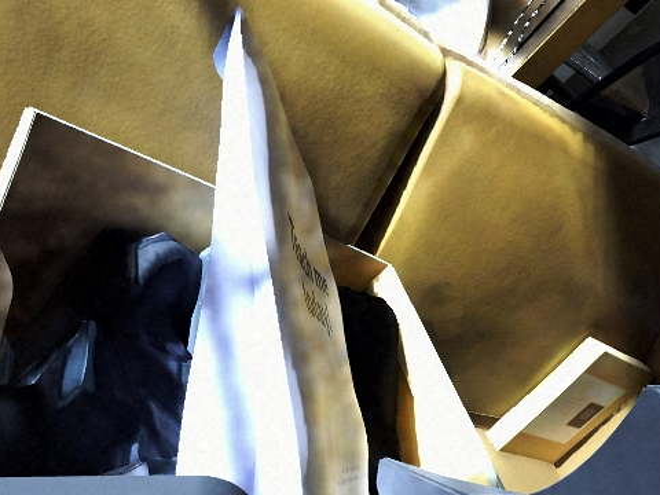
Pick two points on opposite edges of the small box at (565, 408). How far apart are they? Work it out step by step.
Physical span: about 23.3 cm
Opposite edges: (516, 455), (625, 354)
Span in the image = sqrt((625 - 516)^2 + (455 - 354)^2) = 149 px
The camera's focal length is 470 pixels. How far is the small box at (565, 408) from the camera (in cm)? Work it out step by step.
Depth = focal length * physical span / span in the image = 470 * 23.3 / 149 = 73.5 cm
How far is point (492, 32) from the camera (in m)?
0.85
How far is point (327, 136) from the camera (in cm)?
47.0
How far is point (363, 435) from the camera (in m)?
0.32
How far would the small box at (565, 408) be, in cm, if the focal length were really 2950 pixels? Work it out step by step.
Depth = focal length * physical span / span in the image = 2950 * 23.3 / 149 = 461.3 cm
